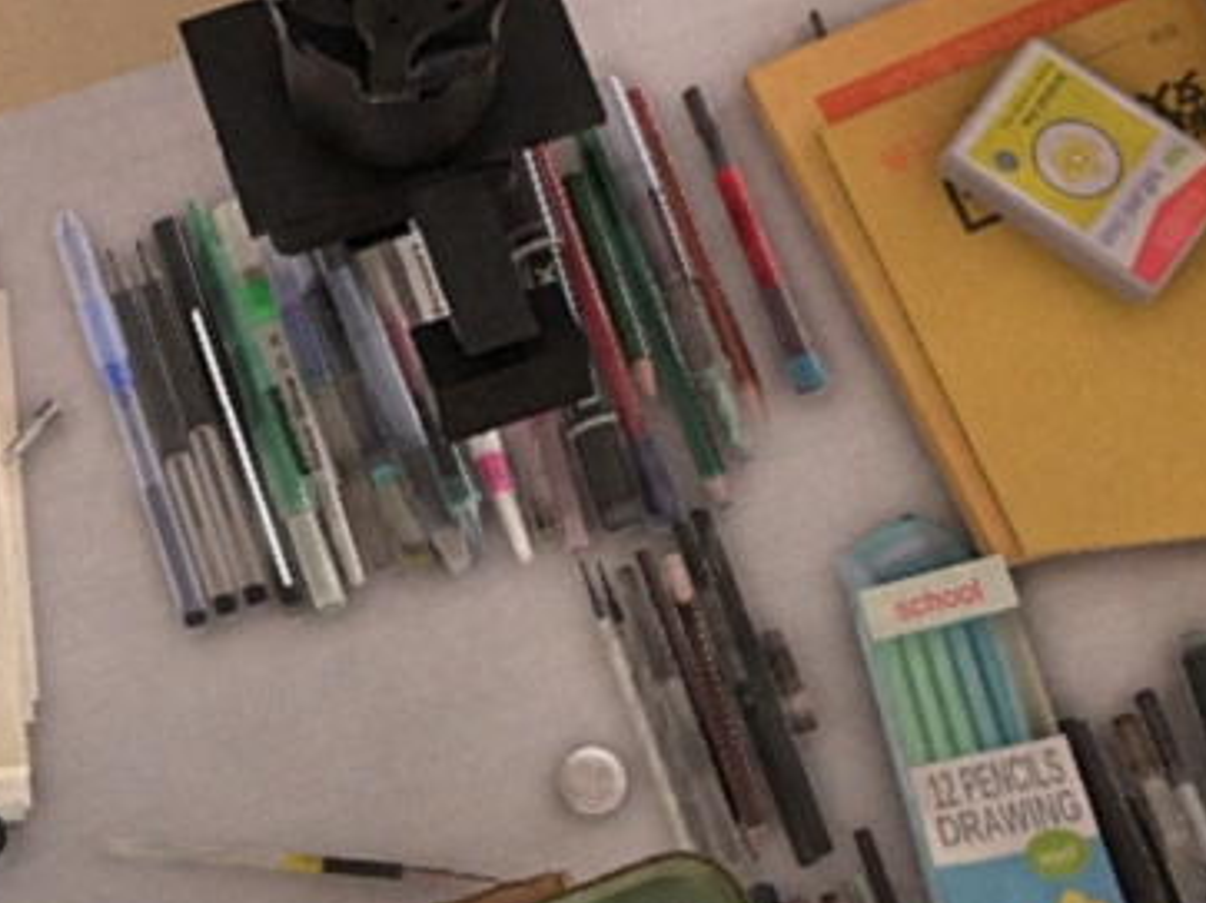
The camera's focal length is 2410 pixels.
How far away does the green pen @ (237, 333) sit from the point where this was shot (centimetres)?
74.1 cm
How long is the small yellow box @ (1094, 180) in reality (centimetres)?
7.6 cm
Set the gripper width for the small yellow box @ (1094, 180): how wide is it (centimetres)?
5.2 cm
